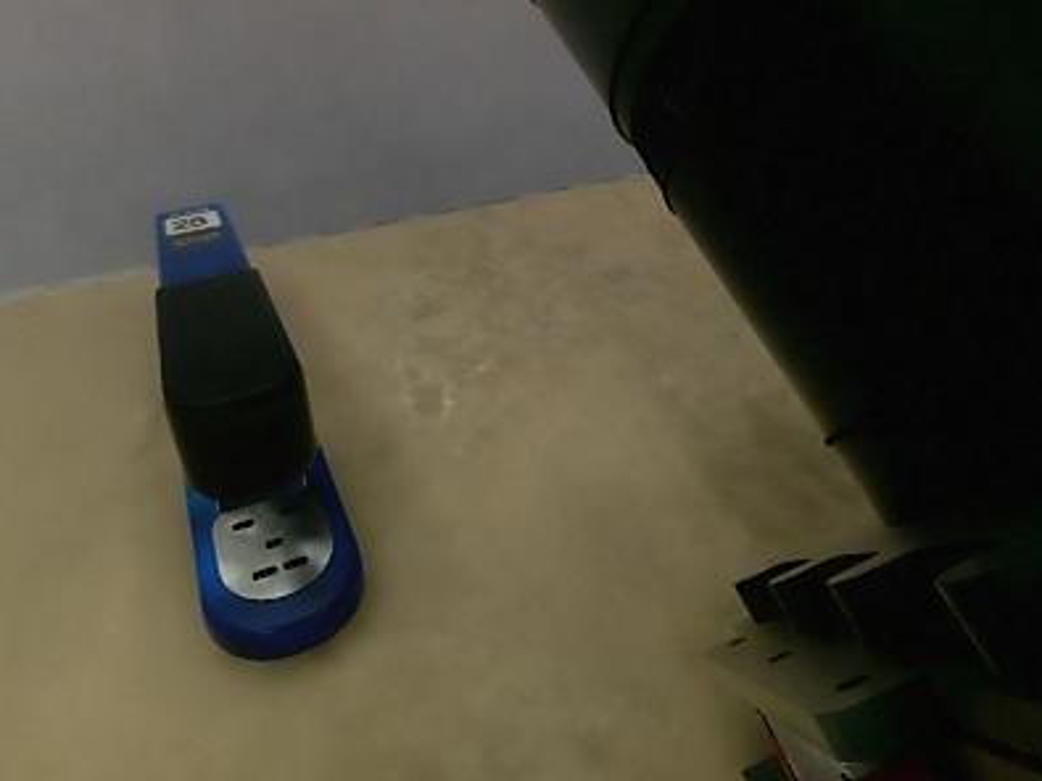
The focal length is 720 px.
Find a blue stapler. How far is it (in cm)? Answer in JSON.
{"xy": [294, 581], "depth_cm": 14.9}
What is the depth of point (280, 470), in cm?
12.8
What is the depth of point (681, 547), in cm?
16.6
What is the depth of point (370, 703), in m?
0.139
